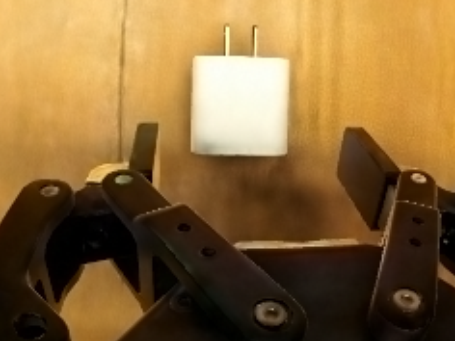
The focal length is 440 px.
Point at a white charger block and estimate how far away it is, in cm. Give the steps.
Location: (226, 116)
Opposite edges: (192, 88), (288, 91)
Size in pixels = sqrt((288 - 192)^2 + (91 - 88)^2) = 96 px
Physical size: about 4.1 cm
Distance = focal length * physical size / size in pixels = 440 * 4.1 / 96 = 18.8 cm
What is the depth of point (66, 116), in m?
0.205
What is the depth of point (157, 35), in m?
0.204
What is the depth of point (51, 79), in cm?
20.2
